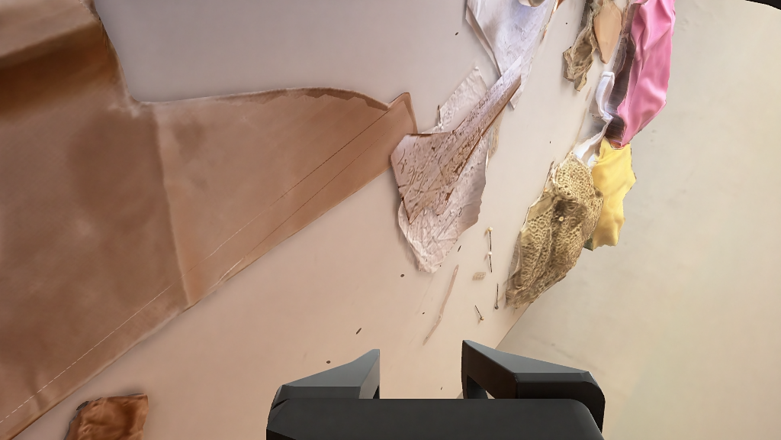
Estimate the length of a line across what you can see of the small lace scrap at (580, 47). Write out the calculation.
Physical size ≈ 8.8 cm
Endpoints: (569, 80), (594, 9)
Size in pixels = √((594 − 569)² + (80 − 9)²) = 75 px
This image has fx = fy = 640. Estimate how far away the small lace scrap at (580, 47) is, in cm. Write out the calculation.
Distance = focal length × physical size / size in pixels = 640 × 8.8 / 75 = 75.1 cm
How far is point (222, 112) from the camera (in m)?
0.34
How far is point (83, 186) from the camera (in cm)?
28.7
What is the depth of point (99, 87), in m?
0.28
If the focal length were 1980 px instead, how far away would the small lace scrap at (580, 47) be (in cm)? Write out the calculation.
Distance = focal length × physical size / size in pixels = 1980 × 8.8 / 75 = 232.3 cm
